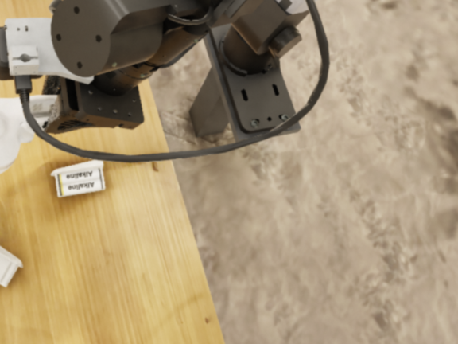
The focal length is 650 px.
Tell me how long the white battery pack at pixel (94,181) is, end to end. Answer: Around 0.050 m long.
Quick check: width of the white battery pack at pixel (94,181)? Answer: Looks like 0.031 m.
